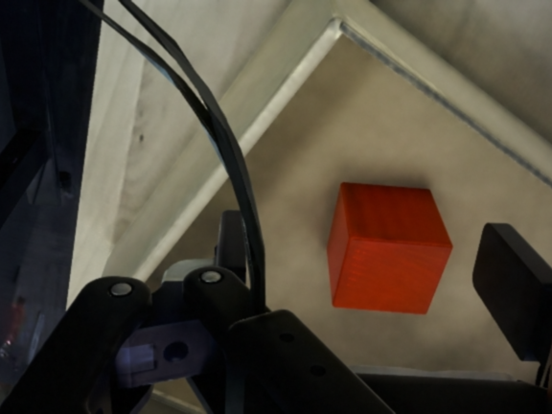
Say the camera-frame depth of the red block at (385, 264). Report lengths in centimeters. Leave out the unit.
28
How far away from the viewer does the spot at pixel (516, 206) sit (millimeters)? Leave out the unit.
321
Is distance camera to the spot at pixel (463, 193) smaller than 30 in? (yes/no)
yes
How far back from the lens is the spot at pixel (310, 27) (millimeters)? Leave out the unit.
203
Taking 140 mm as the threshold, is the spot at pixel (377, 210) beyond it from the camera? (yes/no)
yes
